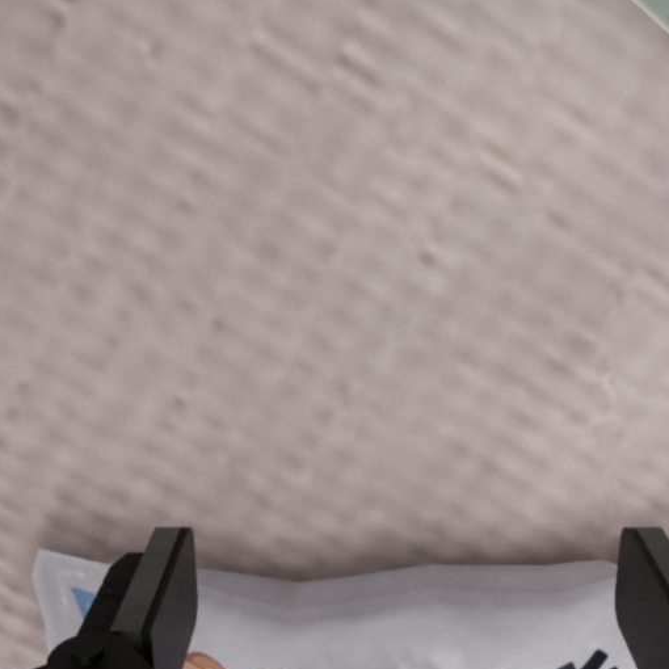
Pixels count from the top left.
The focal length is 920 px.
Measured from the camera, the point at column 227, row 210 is 0.229m away.
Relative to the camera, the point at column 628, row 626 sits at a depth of 0.174m.
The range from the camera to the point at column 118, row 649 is 0.140m.
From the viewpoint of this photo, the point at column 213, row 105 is 0.222m away.
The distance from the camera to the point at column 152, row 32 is 0.217m.
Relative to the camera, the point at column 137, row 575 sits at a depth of 0.162m.
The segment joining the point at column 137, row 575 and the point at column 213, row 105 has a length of 0.114m.
